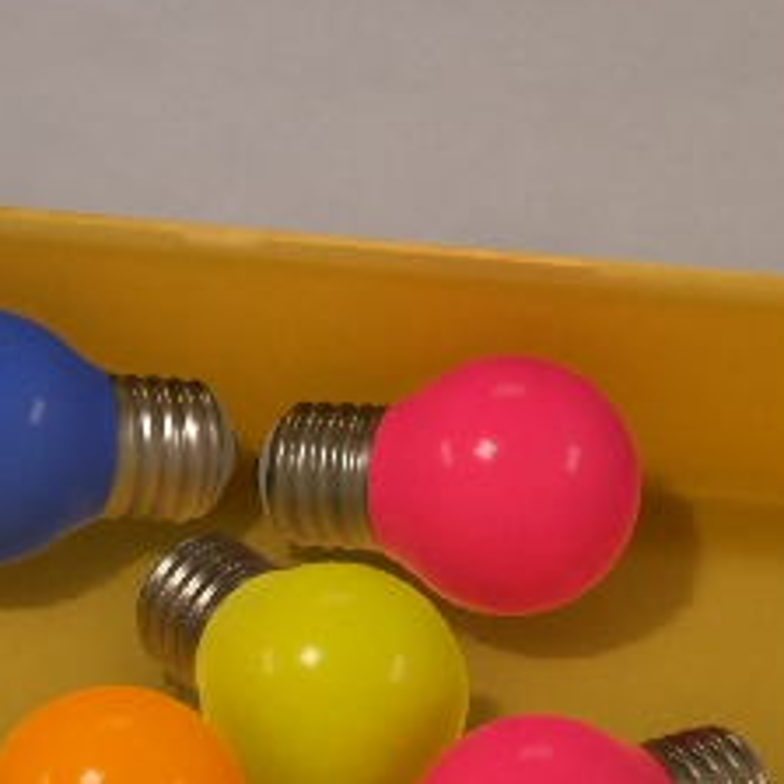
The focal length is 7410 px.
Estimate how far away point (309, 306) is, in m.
1.244
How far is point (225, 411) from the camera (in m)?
1.265
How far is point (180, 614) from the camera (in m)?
1.219
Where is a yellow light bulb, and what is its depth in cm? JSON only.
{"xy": [288, 649], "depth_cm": 119.0}
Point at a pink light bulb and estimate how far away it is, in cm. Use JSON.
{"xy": [467, 495], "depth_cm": 121.9}
